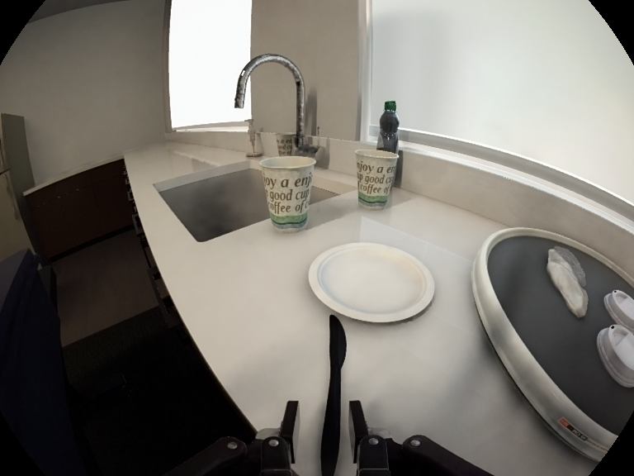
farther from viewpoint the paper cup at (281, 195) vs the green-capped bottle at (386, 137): The green-capped bottle
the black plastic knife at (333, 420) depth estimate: 15 centimetres
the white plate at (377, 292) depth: 28 centimetres
